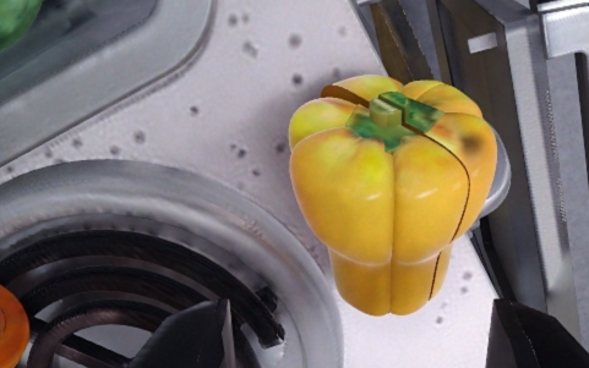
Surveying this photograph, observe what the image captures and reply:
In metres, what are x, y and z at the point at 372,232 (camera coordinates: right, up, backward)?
(0.017, -0.011, -0.138)

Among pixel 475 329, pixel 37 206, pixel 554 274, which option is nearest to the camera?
pixel 37 206

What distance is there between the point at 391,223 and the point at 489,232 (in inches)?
19.80

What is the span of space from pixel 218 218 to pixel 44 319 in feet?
0.235

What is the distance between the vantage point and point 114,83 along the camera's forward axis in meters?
0.178

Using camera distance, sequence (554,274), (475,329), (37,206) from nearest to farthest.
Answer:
(37,206) → (475,329) → (554,274)

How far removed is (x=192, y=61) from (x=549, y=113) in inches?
6.83

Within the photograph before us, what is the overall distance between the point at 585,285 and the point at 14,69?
2.601ft

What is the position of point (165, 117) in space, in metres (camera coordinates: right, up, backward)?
(-0.036, 0.019, -0.184)

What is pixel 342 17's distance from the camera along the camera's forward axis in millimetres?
169

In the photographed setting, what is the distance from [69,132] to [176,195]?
37 millimetres

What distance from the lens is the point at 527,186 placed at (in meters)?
0.294

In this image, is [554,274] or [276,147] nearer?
[276,147]

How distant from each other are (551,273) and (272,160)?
191mm

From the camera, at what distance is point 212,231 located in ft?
0.603

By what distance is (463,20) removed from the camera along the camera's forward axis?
1.256ft

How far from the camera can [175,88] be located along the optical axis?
181 millimetres

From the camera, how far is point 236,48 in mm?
174

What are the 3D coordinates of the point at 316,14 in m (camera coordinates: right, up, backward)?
(0.006, 0.045, -0.169)

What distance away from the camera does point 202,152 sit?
0.616ft

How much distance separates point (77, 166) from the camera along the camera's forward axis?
187 mm

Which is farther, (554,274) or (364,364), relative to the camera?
(554,274)
